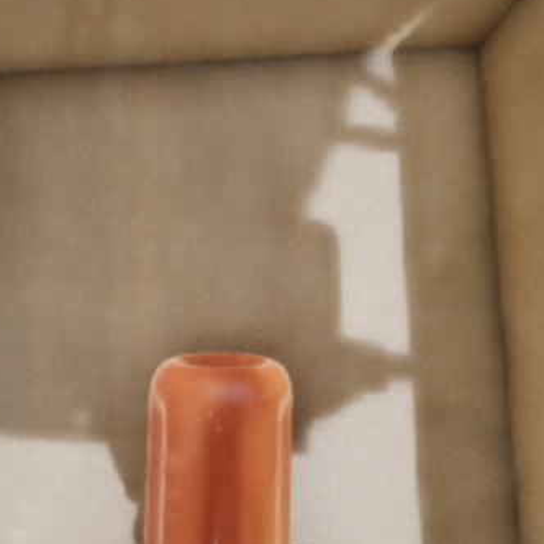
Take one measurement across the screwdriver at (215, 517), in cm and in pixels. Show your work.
Actual span: about 2.9 cm
Endpoints: (145, 517), (289, 519)
Span in pixels = sqrt((289 - 145)^2 + (519 - 517)^2) = 144 px
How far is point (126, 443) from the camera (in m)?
0.122
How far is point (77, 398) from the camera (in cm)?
12.5
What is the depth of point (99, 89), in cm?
13.4
